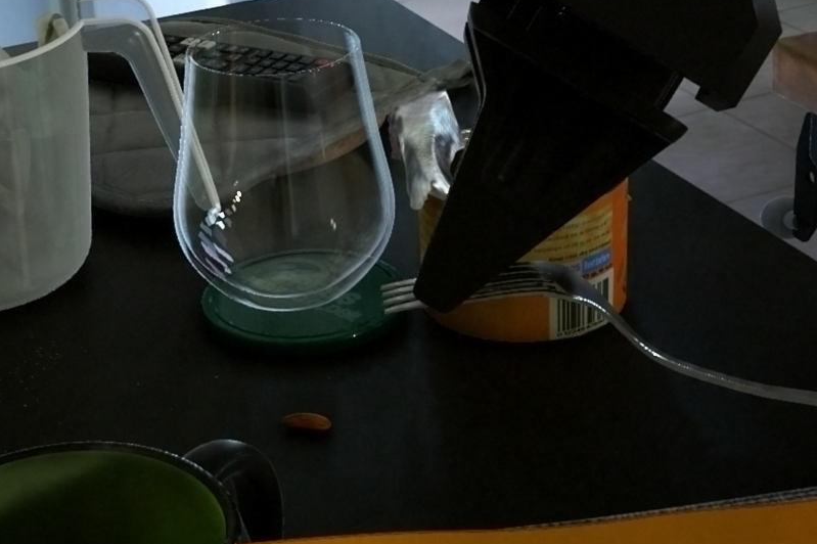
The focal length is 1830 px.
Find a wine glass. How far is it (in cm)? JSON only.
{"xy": [305, 200], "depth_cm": 71.2}
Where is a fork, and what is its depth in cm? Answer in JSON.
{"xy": [529, 279], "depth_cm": 47.5}
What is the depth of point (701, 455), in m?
0.648
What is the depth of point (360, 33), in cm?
108.8
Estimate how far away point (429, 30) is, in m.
1.082
